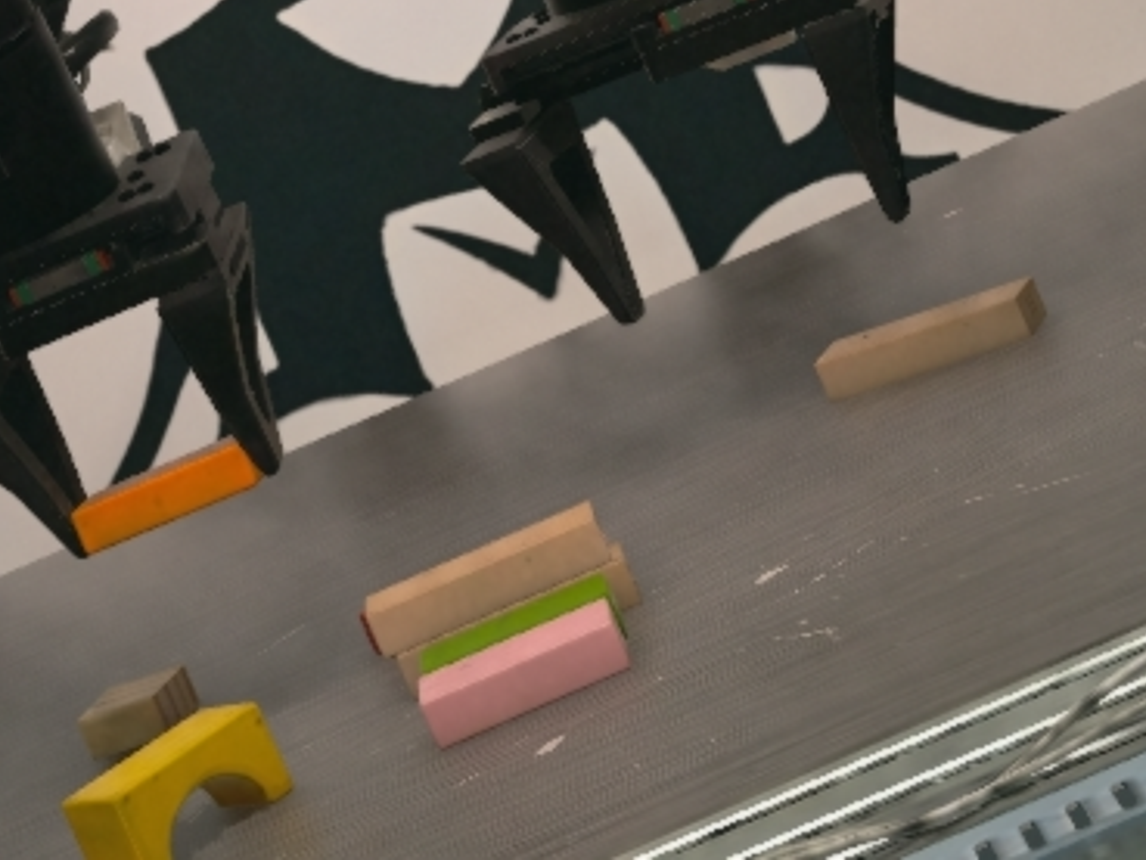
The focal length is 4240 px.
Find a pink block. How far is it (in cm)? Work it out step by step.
Pixel: (517, 662)
Edges: (426, 716), (621, 631)
Apparent size = sqrt((621 - 426)**2 + (716 - 631)**2) = 213 px
True size ~ 6.1 cm
Depth = focal length * true size / apparent size = 4240 * 6.1 / 213 = 121.4 cm
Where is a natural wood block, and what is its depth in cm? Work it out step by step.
Pixel: (1026, 308)
Edges: (820, 377), (1043, 302)
Apparent size = sqrt((1043 - 820)**2 + (377 - 302)**2) = 235 px
True size ~ 7.9 cm
Depth = focal length * true size / apparent size = 4240 * 7.9 / 235 = 142.5 cm
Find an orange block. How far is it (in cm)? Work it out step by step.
Pixel: (97, 532)
Edges: (77, 530), (248, 459)
Apparent size = sqrt((248 - 77)**2 + (530 - 459)**2) = 185 px
True size ~ 5.8 cm
Depth = focal length * true size / apparent size = 4240 * 5.8 / 185 = 132.9 cm
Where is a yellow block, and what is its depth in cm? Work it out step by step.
Pixel: (231, 755)
Edges: (78, 841), (272, 738)
Apparent size = sqrt((272 - 78)**2 + (841 - 738)**2) = 220 px
True size ~ 6.4 cm
Depth = focal length * true size / apparent size = 4240 * 6.4 / 220 = 123.3 cm
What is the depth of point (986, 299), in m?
1.406
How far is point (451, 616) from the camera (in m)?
1.277
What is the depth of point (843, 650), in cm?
114.0
